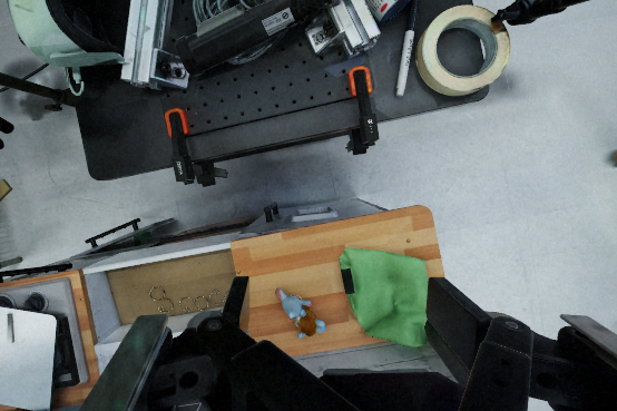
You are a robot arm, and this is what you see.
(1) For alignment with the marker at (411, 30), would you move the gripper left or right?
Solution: right
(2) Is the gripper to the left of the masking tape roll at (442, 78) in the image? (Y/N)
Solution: Y
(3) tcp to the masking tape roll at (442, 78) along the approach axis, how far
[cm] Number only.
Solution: 27.6
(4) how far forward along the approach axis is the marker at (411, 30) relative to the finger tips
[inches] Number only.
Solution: 11.9
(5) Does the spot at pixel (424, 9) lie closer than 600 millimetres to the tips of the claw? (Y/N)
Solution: Y
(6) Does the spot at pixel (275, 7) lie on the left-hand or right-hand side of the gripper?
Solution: left
